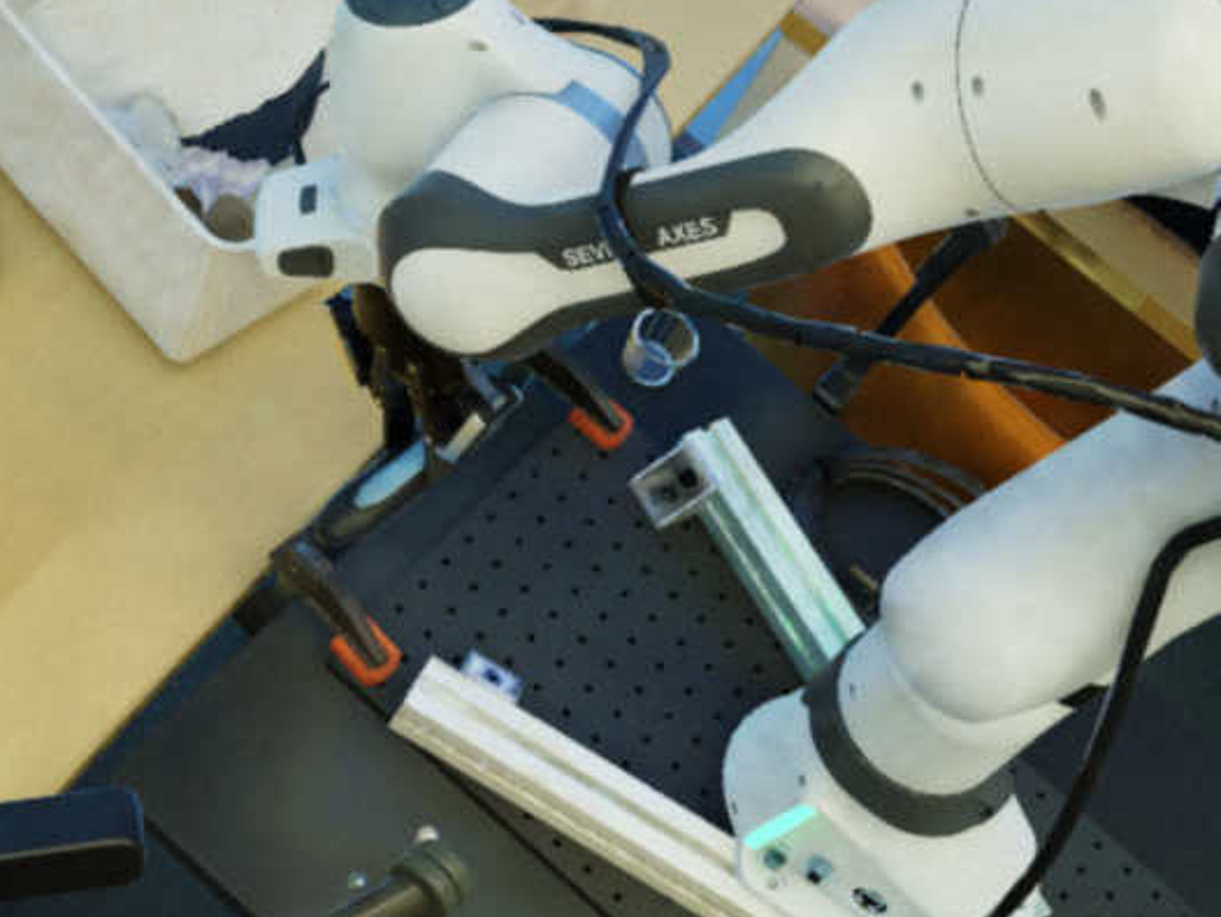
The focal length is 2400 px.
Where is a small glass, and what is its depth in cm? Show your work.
Pixel: (676, 344)
Opposite edges: (628, 373), (684, 316)
Size in pixels = sqrt((684 - 628)^2 + (373 - 316)^2) = 80 px
Actual size: about 5.8 cm
Depth = focal length * actual size / size in pixels = 2400 * 5.8 / 80 = 174.0 cm
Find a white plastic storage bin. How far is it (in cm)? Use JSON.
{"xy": [31, 107], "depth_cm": 159.7}
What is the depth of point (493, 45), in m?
1.179
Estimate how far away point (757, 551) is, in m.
1.641
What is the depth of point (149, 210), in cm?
154.8
